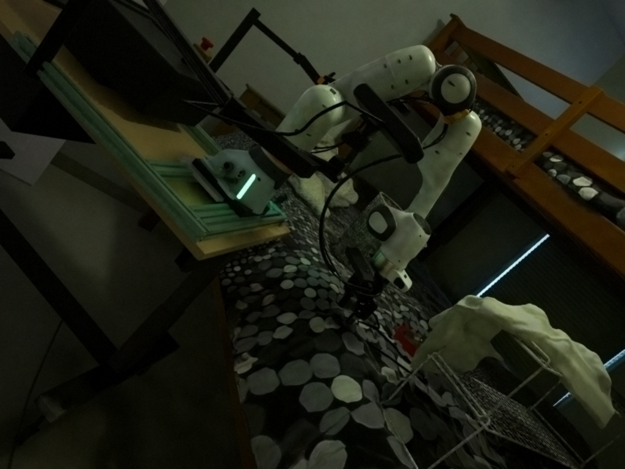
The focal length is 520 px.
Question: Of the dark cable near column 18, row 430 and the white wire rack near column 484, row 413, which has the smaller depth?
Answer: white wire rack

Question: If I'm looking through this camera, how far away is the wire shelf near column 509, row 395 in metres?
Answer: 1.13

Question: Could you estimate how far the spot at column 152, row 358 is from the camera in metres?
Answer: 1.75

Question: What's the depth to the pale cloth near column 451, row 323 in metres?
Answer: 1.27

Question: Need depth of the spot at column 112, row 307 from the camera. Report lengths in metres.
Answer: 2.08

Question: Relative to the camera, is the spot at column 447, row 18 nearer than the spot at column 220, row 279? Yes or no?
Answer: no

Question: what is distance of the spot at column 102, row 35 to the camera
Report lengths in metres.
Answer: 1.40

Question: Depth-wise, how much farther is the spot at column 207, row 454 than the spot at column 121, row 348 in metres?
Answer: 0.30

